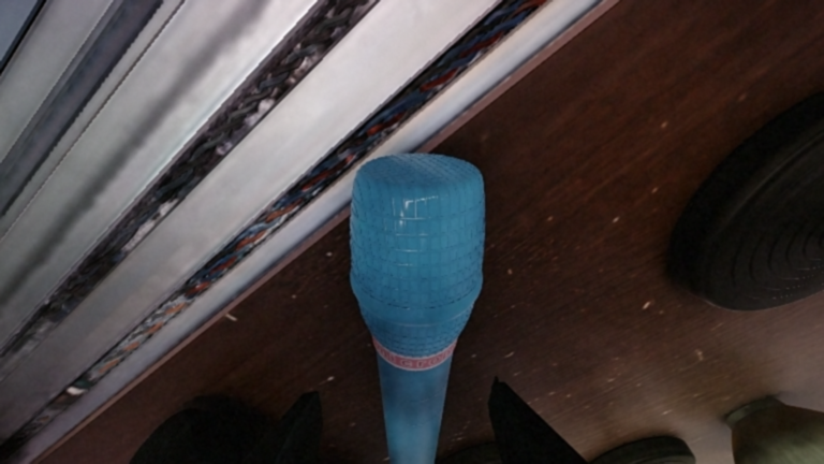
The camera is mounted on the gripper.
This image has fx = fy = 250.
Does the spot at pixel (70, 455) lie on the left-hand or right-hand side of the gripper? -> Left
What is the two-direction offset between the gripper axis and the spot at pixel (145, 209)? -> Left by 0.095 m, then up by 0.062 m
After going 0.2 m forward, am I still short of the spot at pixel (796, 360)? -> Nope
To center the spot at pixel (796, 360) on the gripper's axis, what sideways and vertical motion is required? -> Right by 0.317 m, then down by 0.080 m
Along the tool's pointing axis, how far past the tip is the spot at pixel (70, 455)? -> 0.055 m
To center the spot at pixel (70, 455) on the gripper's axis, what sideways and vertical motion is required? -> Left by 0.217 m, then down by 0.106 m
